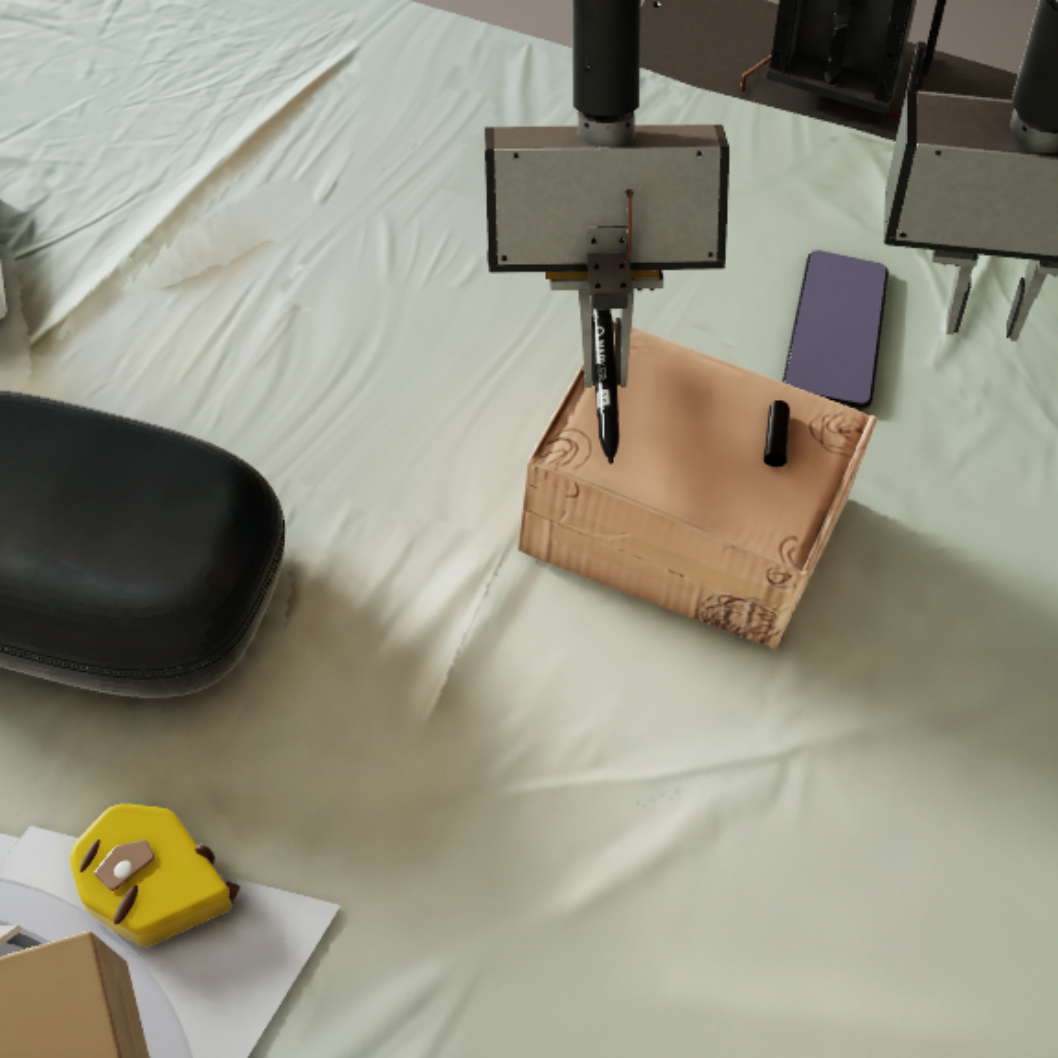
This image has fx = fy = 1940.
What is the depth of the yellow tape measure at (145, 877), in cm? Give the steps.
Physical span ~ 9.1 cm
Edges: (91, 826), (195, 925)
Span in the image = sqrt((195 - 91)**2 + (925 - 826)**2) = 144 px
Depth = focal length * physical span / span in the image = 1940 * 9.1 / 144 = 122.6 cm
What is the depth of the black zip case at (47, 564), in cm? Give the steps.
Physical span ~ 18.3 cm
Edges: (19, 671), (89, 407)
Span in the image = sqrt((89 - 19)**2 + (671 - 407)**2) = 273 px
Depth = focal length * physical span / span in the image = 1940 * 18.3 / 273 = 130.0 cm
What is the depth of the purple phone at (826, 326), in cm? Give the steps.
Physical span ~ 6.8 cm
Edges: (793, 320), (879, 337)
Span in the image = sqrt((879 - 793)**2 + (337 - 320)**2) = 88 px
Depth = focal length * physical span / span in the image = 1940 * 6.8 / 88 = 149.9 cm
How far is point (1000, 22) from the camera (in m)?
2.849
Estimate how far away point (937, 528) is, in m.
1.424
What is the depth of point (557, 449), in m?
1.307
